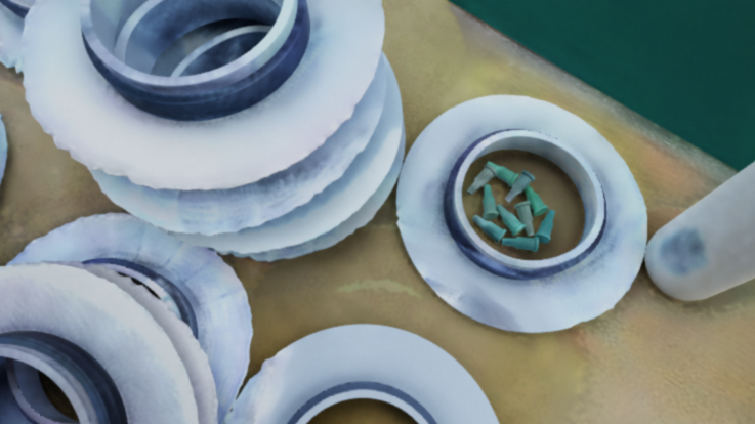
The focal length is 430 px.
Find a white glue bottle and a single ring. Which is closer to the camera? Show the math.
White glue bottle: pixel (749, 208), depth ≈ 13.8 cm
Single ring: pixel (599, 263), depth ≈ 18.7 cm
Compare the depths: 13.8 < 18.7
Closer to the camera: white glue bottle
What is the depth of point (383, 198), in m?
0.174
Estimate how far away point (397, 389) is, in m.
0.163
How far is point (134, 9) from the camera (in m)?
0.157
